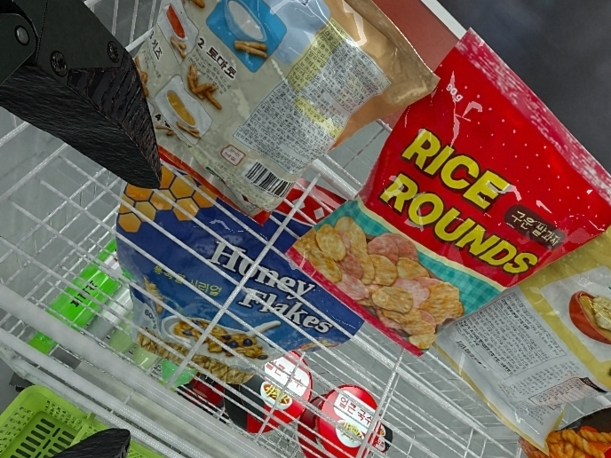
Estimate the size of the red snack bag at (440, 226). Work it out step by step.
True size ≈ 21.6 cm
Opposite edges: (354, 312), (553, 114)
Size in the image = sqrt((553 - 354)^2 + (312 - 114)^2) = 281 px
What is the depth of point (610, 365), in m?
0.384
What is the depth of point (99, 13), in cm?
139.2
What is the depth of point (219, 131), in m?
0.305
